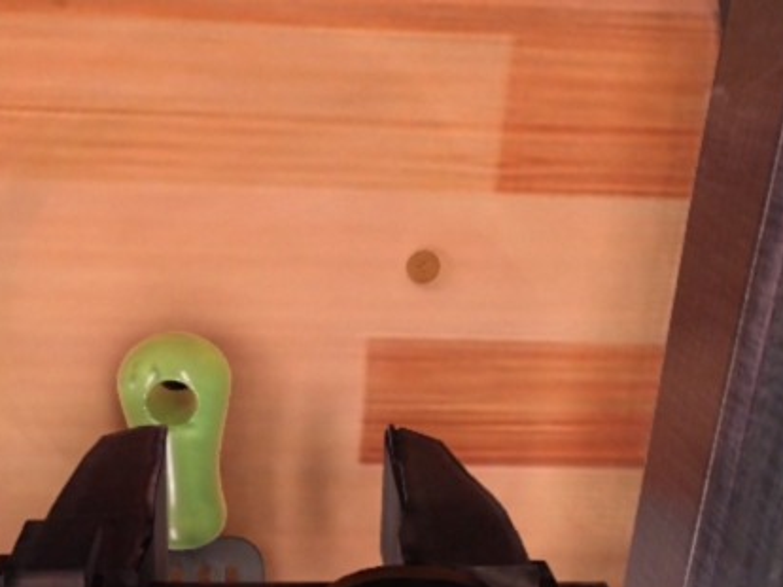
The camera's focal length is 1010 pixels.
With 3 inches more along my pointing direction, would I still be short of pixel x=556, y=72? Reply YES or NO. NO
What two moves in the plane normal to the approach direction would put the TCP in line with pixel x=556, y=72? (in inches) right: 2.2 inches; up: 2.6 inches
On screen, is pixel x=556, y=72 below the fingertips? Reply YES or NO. NO
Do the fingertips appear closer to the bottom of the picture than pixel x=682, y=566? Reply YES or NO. NO
